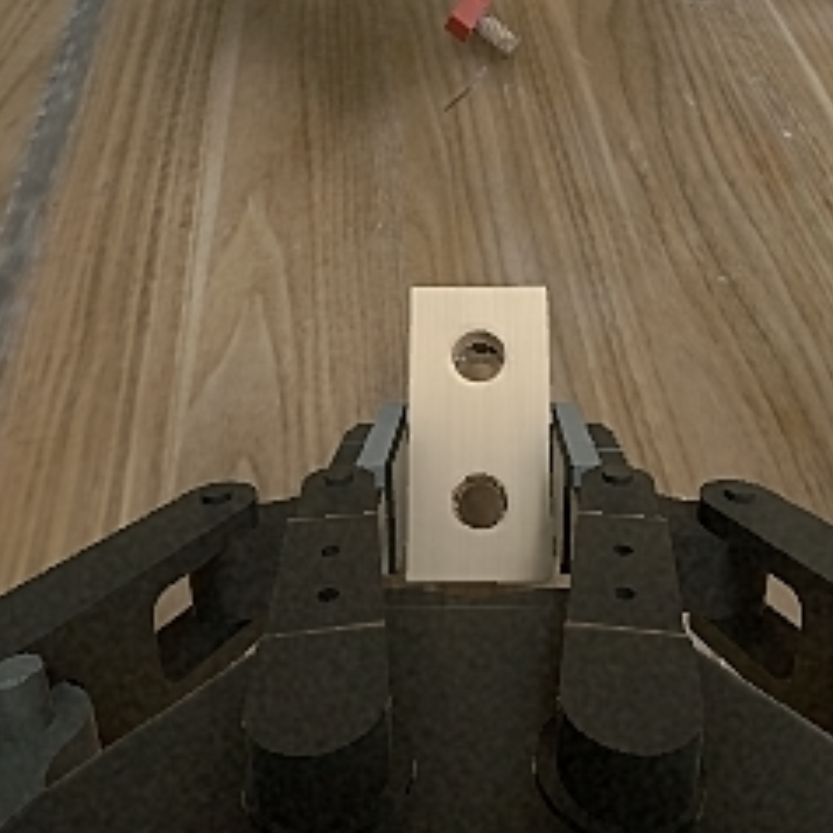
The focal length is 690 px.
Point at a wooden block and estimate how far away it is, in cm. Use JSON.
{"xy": [463, 449], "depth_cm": 14.2}
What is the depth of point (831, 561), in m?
0.091
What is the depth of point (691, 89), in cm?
32.9
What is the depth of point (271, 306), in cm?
26.9
